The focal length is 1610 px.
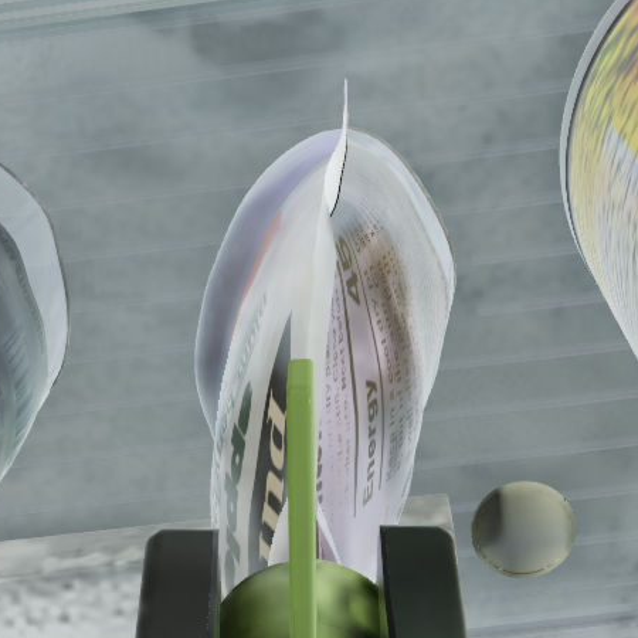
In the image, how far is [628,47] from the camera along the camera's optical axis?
0.770 feet

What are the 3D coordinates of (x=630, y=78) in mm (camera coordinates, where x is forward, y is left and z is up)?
(227, -44, 34)

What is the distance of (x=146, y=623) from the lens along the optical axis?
135mm

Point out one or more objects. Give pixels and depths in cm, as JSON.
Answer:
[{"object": "small round disc", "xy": [518, 522], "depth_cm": 29.1}]

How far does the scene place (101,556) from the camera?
0.283 meters

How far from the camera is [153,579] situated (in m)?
0.140

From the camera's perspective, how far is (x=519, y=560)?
29.4 centimetres

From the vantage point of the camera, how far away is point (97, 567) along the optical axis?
0.280m

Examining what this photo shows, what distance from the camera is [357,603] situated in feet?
0.466

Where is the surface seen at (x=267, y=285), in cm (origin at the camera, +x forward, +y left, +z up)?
(19.1, 0.6, 0.4)

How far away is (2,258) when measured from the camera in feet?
0.822
